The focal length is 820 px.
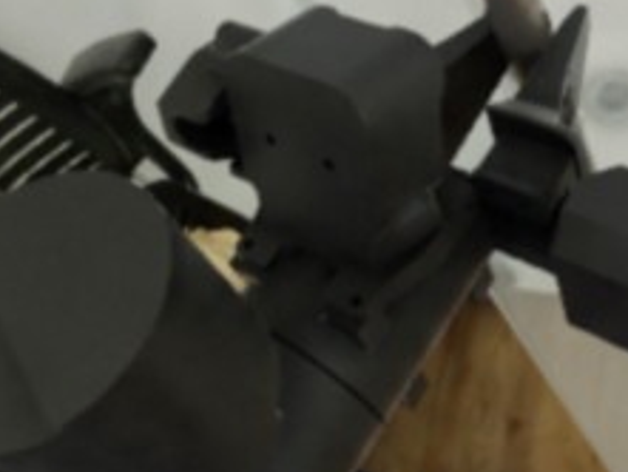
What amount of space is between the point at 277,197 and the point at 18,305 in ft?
0.278

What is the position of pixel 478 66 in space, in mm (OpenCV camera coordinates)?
(59, -60, 282)

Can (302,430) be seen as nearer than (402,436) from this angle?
Yes

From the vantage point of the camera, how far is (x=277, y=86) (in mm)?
197

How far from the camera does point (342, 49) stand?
195 millimetres

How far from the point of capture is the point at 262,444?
0.621 feet

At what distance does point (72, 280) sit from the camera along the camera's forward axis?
158mm

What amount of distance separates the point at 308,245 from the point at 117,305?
87mm

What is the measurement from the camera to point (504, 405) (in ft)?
4.311

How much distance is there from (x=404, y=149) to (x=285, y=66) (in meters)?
0.035

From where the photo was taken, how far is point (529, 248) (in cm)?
23.5

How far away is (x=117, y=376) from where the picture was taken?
0.470 ft

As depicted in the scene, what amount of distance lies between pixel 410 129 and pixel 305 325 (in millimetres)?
61

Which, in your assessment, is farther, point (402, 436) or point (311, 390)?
point (402, 436)

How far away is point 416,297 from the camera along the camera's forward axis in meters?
0.230

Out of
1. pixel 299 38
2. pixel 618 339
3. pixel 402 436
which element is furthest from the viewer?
pixel 402 436

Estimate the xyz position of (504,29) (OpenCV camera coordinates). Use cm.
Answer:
(6.3, -6.8, 26.1)

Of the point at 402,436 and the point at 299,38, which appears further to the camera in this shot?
the point at 402,436

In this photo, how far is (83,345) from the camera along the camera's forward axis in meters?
0.149

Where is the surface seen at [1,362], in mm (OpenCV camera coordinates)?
(-56, 22, 156)

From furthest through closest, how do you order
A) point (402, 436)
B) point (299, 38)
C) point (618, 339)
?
point (402, 436) > point (618, 339) > point (299, 38)

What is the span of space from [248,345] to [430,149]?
0.069 metres

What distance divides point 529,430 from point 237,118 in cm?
116.9
